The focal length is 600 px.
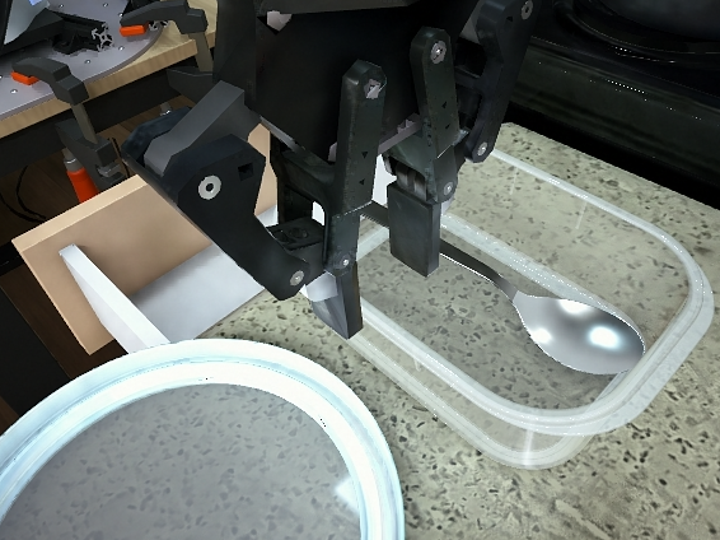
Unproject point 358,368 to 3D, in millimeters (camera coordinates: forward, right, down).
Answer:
(302, -1, 49)

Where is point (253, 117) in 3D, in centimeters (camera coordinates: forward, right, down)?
(14.6, -2.6, -3.7)

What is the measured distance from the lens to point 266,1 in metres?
0.126

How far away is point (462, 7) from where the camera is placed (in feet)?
0.566

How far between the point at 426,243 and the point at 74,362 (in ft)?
4.535

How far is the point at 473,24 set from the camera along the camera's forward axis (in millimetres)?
188

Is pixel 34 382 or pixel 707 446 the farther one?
pixel 34 382

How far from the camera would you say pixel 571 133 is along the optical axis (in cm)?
40.9

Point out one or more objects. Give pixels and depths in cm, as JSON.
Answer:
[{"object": "spoon", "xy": [588, 341], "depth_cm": 29.6}]

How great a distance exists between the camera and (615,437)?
0.872 feet

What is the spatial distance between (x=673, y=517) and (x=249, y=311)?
22.3 cm

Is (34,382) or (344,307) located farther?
(34,382)

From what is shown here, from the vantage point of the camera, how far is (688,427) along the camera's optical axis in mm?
266

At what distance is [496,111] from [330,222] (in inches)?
3.00

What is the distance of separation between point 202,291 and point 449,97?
15.34 inches

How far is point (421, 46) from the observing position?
158 mm

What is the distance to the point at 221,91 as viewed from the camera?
14.3 centimetres
